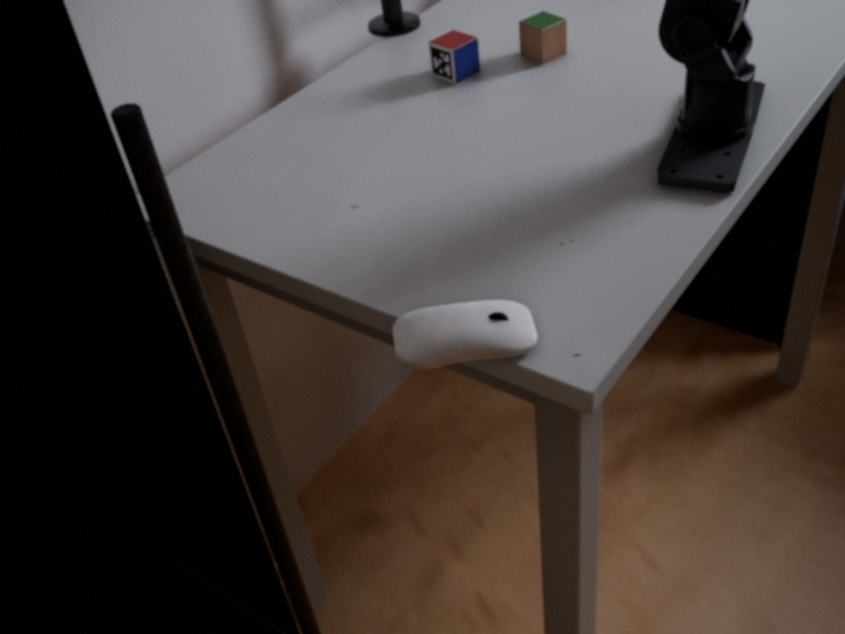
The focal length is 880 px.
Planning a pinch grasp on the toy cube seen at (450,49): how wide is it?
I'd estimate 56 mm.
How wide is the wooden cube seen at (548,40), for grasping purposes?
About 54 mm.
Give me a length estimate for the white computer mouse.
That's around 105 mm.
Would you say the wooden cube seen at (548,40) or the white computer mouse is farther from the camera?
The wooden cube, I'd say.
